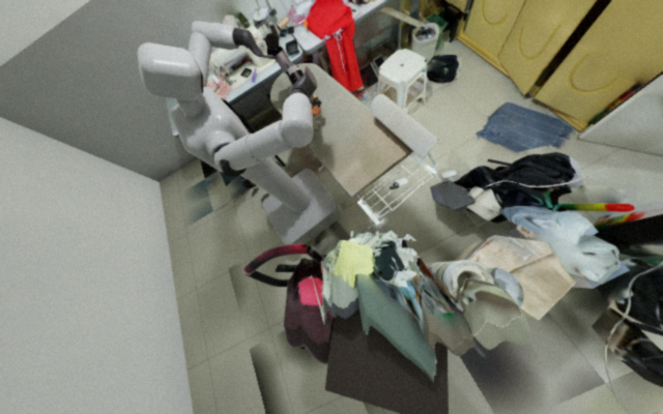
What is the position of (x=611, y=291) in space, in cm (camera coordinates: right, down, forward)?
(147.4, 44.4, 111.0)

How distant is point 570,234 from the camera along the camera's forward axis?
3.588 feet

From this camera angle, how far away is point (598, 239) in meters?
1.08

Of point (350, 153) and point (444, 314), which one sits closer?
point (444, 314)

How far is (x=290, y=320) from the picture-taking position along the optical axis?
1.00m

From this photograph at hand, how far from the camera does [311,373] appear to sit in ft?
5.03

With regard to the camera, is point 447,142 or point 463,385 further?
point 447,142

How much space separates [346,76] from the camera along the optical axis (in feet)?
5.92

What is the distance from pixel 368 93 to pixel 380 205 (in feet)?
3.81

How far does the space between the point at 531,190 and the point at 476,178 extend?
288 mm

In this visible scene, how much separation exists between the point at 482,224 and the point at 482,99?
3.665ft

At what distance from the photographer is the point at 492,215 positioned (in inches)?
49.73

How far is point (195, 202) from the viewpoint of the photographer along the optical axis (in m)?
2.33

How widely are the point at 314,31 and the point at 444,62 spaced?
1250 mm

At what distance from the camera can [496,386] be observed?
1.26 meters

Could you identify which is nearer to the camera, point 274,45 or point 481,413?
point 274,45

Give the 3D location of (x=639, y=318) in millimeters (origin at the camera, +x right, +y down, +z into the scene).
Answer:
(1475, 533, 1010)

